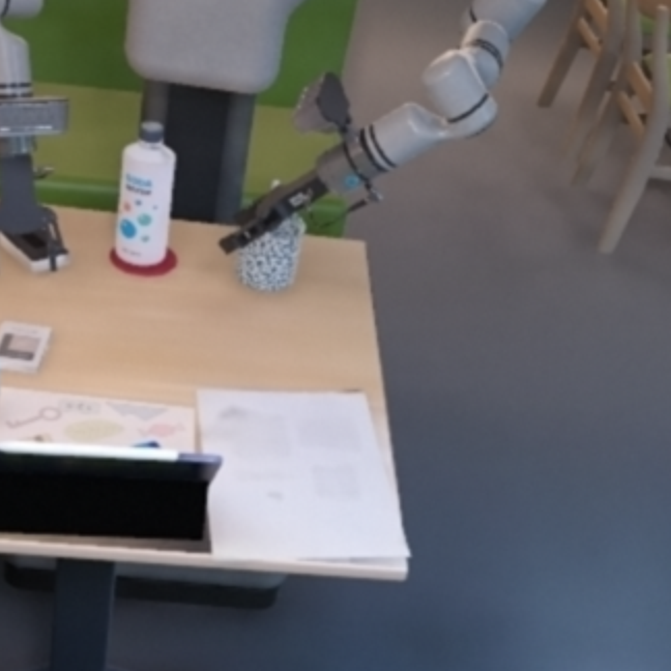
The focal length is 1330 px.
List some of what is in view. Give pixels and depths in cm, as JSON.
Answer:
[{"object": "black tablet", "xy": [56, 502], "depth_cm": 135.9}, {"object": "white water bottle", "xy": [135, 210], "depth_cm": 177.6}, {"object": "white paper sheet", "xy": [332, 504], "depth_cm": 147.6}]

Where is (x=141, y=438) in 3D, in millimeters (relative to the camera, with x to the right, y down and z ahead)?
(-219, 116, 1521)

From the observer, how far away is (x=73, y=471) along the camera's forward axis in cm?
133.8

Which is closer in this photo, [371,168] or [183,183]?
[371,168]

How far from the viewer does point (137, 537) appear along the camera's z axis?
138.4 centimetres

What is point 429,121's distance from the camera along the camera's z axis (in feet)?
4.976

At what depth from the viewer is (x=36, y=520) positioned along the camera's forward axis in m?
1.362

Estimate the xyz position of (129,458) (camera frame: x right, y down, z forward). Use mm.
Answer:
(-196, 117, 1277)

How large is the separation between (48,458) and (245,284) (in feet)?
1.957

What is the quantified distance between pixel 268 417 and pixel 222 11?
1.821 ft

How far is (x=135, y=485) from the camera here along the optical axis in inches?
53.78

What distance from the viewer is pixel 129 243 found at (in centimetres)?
180.4

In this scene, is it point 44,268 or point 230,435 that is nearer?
point 230,435

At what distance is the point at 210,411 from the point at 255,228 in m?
0.223

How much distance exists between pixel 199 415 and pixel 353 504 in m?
0.222

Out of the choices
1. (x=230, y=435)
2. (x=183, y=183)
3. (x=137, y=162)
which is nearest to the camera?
(x=230, y=435)

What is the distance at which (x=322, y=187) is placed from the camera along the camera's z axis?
156.8 cm

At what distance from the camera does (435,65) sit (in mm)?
1473
